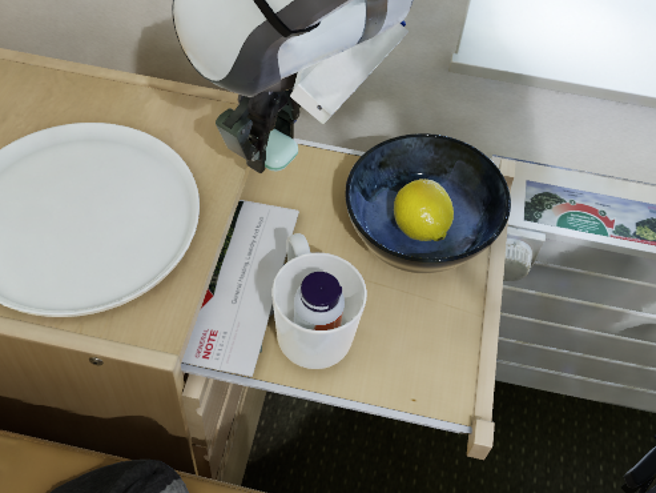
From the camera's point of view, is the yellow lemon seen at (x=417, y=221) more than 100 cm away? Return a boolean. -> false
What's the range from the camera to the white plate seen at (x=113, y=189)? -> 87.6 cm
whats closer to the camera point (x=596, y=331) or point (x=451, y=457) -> point (x=596, y=331)
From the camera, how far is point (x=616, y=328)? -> 118.7 cm
